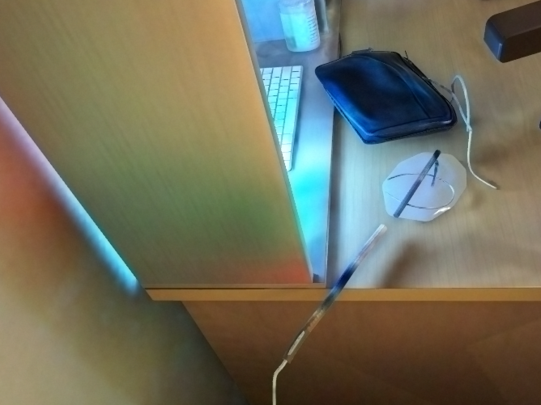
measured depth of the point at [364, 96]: 761 mm
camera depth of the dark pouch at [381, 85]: 772 mm
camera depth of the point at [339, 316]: 720 mm
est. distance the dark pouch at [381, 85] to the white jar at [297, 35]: 250 mm
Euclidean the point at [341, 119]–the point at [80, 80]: 499 mm
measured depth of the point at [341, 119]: 827 mm
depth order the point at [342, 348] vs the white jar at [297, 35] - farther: The white jar at [297, 35]
